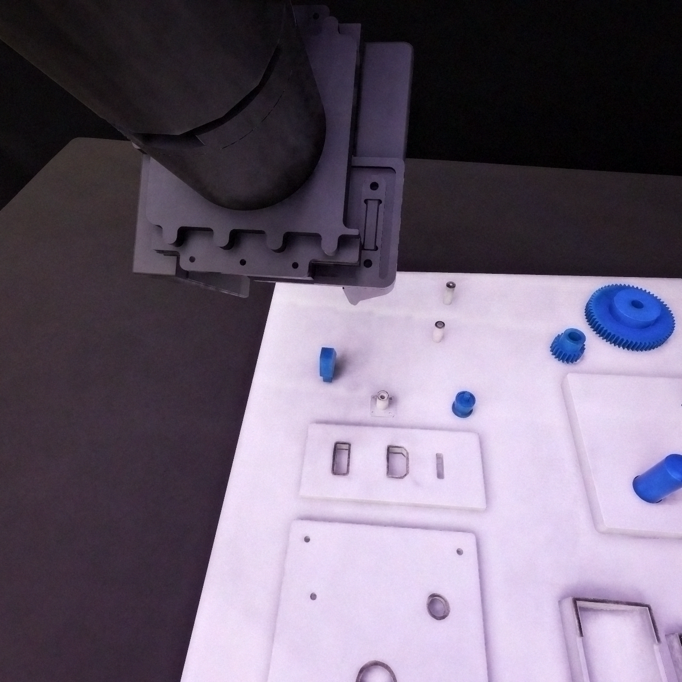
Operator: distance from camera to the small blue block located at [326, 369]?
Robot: Approximately 32.5 centimeters
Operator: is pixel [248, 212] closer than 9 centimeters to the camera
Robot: No
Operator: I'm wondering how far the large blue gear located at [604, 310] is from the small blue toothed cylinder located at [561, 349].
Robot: Approximately 5.7 centimeters
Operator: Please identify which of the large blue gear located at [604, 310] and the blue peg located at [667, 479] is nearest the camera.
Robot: The blue peg
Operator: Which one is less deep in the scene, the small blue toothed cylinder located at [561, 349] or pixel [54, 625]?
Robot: Pixel [54, 625]
